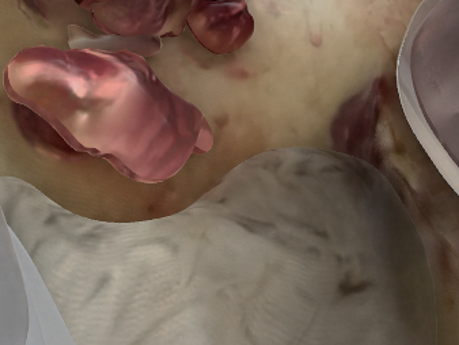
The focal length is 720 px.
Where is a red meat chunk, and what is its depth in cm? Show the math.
Location: (159, 122)
Endpoints: (35, 46), (184, 163)
Span in the image = sqrt((184 - 35)^2 + (163 - 46)^2) = 189 px
Real span ≈ 9.4 cm
Distance = focal length * real span / span in the image = 720 * 9.4 / 189 = 35.8 cm
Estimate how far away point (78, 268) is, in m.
0.34
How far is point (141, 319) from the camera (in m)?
0.35
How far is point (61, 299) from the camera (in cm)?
34.1
